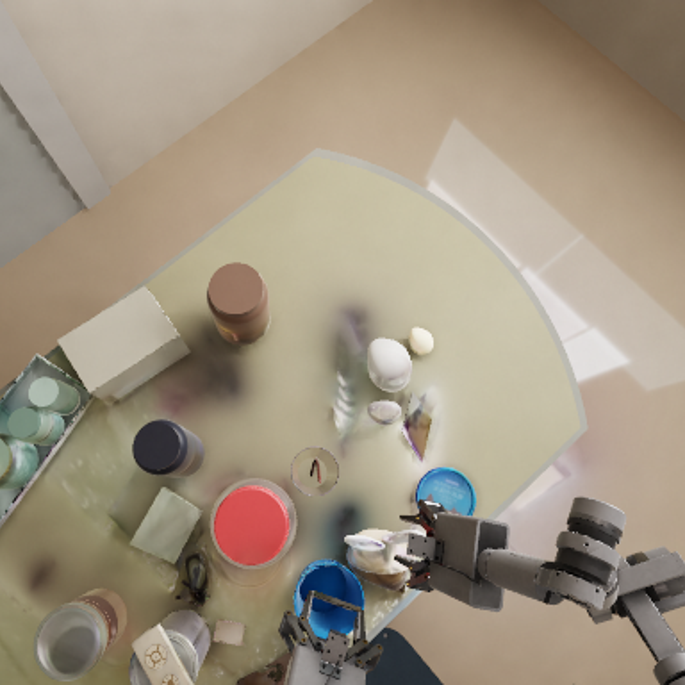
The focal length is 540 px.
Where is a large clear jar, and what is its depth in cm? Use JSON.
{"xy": [239, 534], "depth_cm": 84.5}
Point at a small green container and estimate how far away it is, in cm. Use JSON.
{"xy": [66, 402], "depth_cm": 102.6}
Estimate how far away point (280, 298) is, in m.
1.16
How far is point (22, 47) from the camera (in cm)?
138.1
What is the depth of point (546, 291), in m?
1.99
